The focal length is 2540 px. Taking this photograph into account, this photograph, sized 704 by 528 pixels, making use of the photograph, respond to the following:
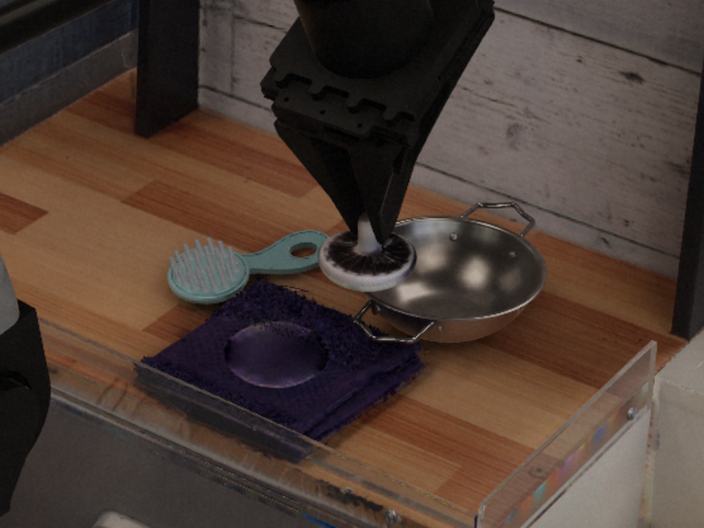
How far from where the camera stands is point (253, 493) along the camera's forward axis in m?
1.188

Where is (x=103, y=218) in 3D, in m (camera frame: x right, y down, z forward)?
(-0.132, -0.024, 1.343)

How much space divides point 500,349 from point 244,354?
0.129 metres

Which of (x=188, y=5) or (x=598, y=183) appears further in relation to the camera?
(x=188, y=5)

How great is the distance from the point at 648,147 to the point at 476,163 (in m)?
0.108

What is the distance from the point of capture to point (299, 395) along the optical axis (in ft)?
3.914

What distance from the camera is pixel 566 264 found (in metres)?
1.320

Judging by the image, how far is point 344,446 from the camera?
3.860 feet

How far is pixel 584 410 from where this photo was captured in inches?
45.89

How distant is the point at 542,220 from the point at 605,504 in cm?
17.8

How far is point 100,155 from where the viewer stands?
55.15 inches

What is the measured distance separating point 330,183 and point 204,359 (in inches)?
4.25

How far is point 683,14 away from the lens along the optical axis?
123.9 centimetres

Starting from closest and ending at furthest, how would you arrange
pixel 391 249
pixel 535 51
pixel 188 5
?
pixel 391 249 → pixel 535 51 → pixel 188 5

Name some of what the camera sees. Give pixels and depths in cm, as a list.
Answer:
- round knobbed disc [367, 257]: 121.4 cm
- light blue hairbrush [189, 281]: 126.4 cm
- silver metal container [453, 260]: 129.4 cm

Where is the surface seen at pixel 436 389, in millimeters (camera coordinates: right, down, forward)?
(41, 60, 1219)

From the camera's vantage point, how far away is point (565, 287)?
4.267ft

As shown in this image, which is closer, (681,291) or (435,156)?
(681,291)
